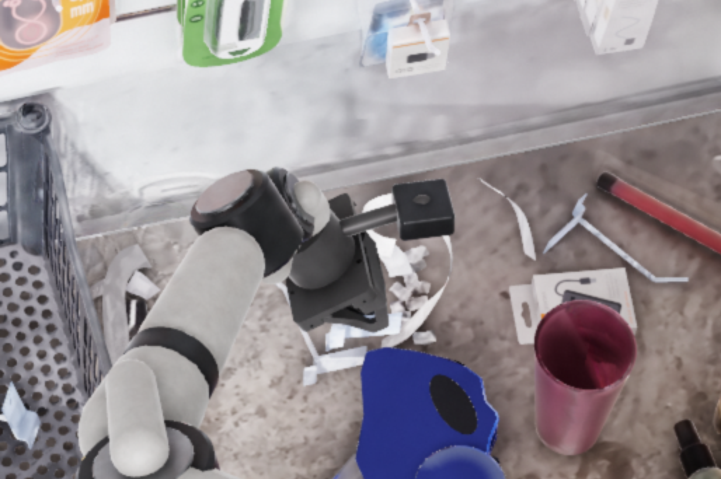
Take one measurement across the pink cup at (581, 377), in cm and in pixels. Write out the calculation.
Real size ≈ 7.7 cm
Edges: (534, 377), (628, 377)
Size in pixels = 628 − 534 = 94 px
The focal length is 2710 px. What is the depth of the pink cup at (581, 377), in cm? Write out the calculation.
Depth = focal length × real size ÷ size in pixels = 2710 × 7.7 ÷ 94 = 222.0 cm
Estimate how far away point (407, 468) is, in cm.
215.7
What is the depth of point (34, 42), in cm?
200.1
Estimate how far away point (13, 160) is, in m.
2.170
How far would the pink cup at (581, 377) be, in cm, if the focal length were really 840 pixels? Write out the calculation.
Depth = focal length × real size ÷ size in pixels = 840 × 7.7 ÷ 94 = 68.8 cm
